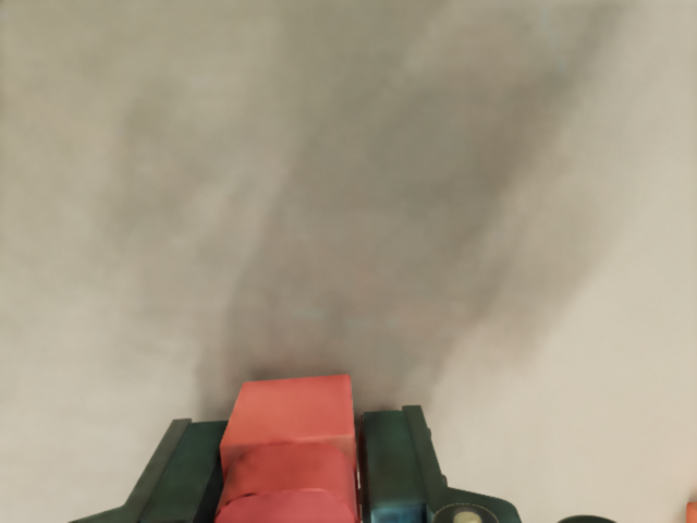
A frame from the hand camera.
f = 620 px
Camera-to-point (677, 451) range? [inches] Approx. 7.4 inches
I want to know how far point (505, 158) is from point (647, 375). [inches] Approx. 3.0 inches
Could you check if point (355, 82) is closer to the camera than 9 inches? (yes/no) Yes
Compute the depth of point (647, 375) in camera coordinates. [inches] Approx. 7.2 inches
Now find how far point (523, 94) is from point (355, 82). [inches] Approx. 1.8 inches
